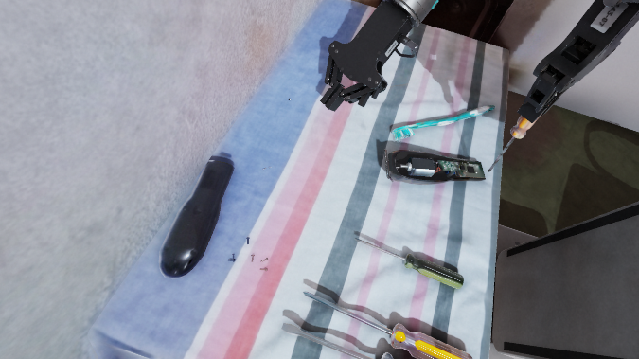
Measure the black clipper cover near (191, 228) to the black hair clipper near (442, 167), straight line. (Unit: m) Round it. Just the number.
0.31
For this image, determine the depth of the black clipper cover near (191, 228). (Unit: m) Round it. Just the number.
0.36
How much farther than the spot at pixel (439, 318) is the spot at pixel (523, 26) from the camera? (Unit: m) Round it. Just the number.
0.68
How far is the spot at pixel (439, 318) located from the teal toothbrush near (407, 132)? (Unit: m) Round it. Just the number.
0.23
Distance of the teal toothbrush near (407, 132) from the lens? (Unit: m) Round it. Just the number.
0.40
